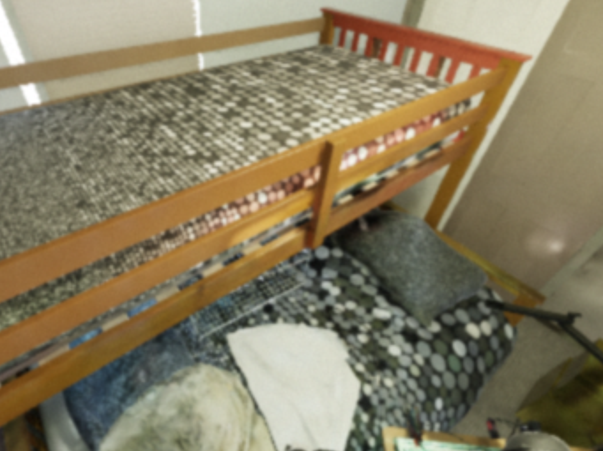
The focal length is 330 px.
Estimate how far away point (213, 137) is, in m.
1.091
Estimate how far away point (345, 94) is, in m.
1.381
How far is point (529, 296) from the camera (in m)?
1.583
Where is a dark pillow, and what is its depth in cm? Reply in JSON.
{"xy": [398, 259], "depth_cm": 172.5}
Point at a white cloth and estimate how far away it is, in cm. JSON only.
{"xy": [308, 372], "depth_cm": 141.6}
